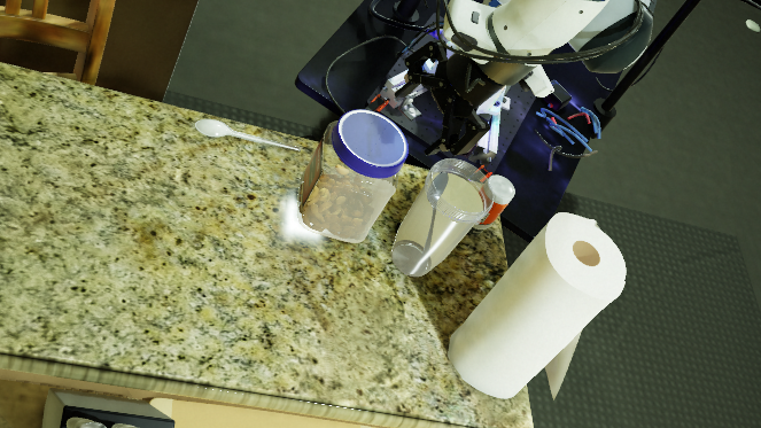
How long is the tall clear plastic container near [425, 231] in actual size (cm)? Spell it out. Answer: twenty centimetres
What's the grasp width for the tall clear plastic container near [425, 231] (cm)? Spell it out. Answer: nine centimetres
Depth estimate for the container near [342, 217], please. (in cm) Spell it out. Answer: one hundred sixty-one centimetres
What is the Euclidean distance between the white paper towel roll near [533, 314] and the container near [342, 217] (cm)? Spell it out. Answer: thirty-four centimetres
